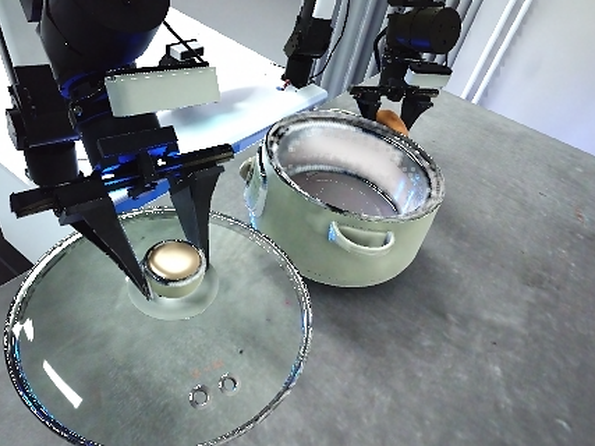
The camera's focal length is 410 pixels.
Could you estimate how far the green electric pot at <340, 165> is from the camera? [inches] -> 25.6
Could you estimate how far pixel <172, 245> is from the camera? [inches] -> 12.3
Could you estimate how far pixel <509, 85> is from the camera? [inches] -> 65.7
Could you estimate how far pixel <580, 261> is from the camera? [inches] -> 27.4
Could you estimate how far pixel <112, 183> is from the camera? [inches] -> 11.4
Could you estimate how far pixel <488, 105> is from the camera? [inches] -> 68.7
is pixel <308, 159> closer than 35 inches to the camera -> yep
